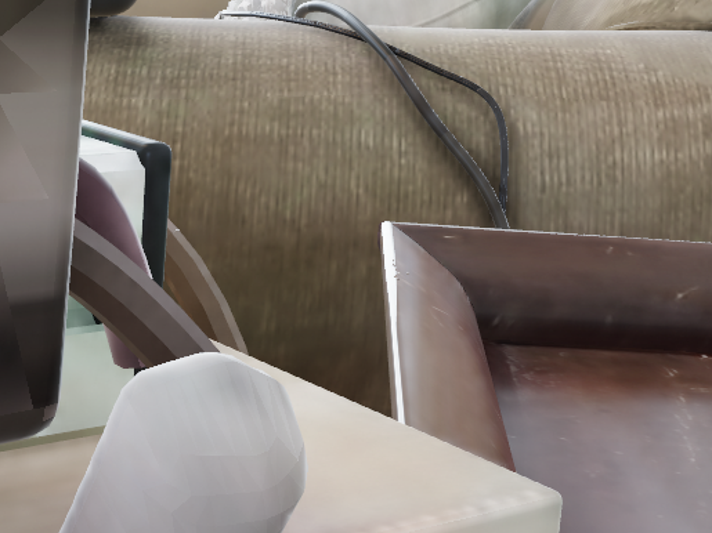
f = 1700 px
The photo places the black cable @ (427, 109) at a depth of 77.3 centimetres.
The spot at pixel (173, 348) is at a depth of 17.2 centimetres.
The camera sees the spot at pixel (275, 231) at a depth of 76.5 centimetres.
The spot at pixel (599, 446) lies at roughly 44.5 centimetres from the camera.
